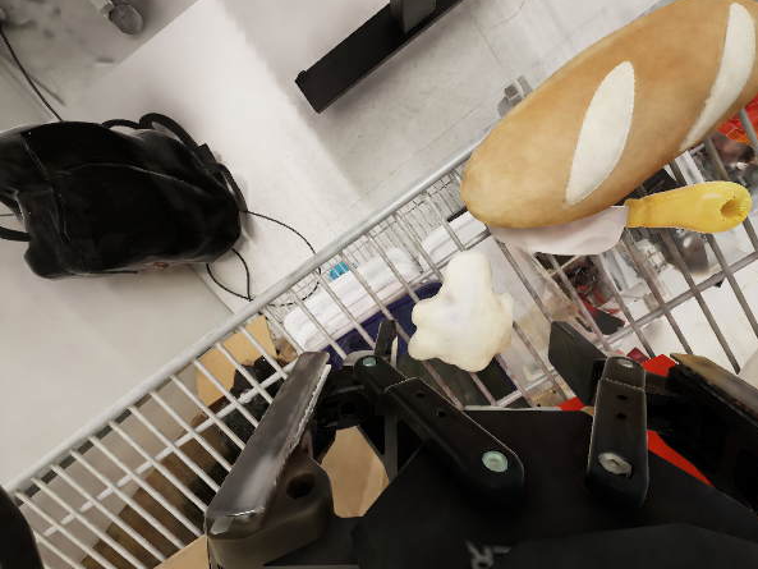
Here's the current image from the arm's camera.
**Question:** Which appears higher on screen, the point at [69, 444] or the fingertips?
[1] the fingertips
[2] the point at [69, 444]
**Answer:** 1

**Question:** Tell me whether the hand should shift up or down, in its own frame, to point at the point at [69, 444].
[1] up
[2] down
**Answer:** 2

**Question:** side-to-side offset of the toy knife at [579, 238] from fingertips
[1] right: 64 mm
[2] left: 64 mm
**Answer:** 1

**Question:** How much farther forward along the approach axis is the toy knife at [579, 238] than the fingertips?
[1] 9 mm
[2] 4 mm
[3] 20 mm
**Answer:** 3

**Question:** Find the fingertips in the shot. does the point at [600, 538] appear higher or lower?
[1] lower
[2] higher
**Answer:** 1

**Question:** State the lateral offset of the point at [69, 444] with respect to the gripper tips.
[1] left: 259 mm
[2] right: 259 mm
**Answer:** 1

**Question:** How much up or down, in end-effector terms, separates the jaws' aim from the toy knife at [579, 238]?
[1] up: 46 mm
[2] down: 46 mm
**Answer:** 1

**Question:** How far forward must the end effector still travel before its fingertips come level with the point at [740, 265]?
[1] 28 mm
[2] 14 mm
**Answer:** 1

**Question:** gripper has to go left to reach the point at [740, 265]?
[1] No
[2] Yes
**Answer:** 1

